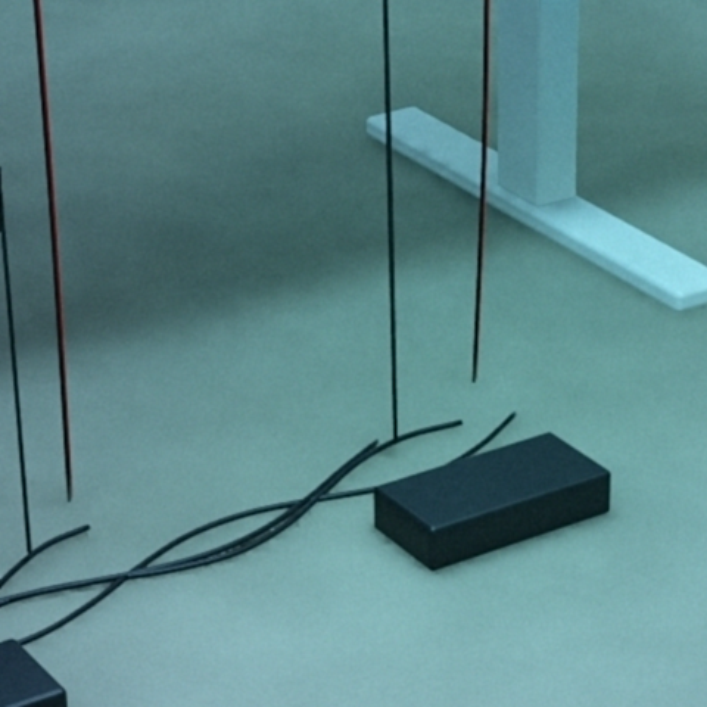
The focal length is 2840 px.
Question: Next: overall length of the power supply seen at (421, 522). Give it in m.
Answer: 0.23 metres

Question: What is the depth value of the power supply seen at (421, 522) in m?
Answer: 2.78 metres

